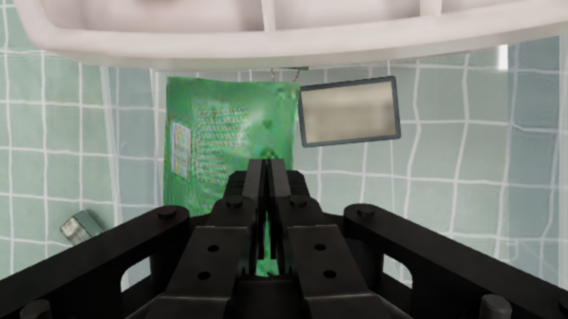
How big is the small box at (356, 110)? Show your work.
True size ≈ 5.1 cm
Edge pixels: (298, 116), (398, 106)
Size in pixels = √((398 - 298)² + (116 - 106)²) = 100 px
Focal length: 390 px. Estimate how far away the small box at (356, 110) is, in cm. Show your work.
Distance from the camera = focal length · true size / size in pixels = 390 · 5.1 / 100 = 19.9 cm
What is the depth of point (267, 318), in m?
0.071
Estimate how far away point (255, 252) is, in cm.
11.4
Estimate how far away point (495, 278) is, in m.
0.080
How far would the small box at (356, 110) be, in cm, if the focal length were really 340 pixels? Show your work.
Distance from the camera = focal length · true size / size in pixels = 340 · 5.1 / 100 = 17.3 cm
